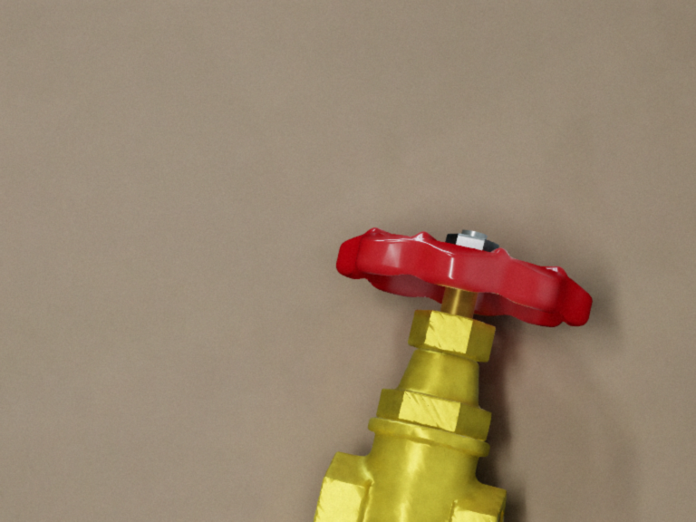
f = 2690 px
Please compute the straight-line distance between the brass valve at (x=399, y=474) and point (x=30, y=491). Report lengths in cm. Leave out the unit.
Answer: 8.7
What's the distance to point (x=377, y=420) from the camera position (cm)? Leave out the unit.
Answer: 56.9
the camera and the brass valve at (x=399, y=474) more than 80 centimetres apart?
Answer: No.
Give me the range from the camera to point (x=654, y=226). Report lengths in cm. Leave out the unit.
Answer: 61.1
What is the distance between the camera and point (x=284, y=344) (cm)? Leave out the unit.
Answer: 60.4
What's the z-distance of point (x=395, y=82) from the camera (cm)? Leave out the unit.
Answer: 62.8
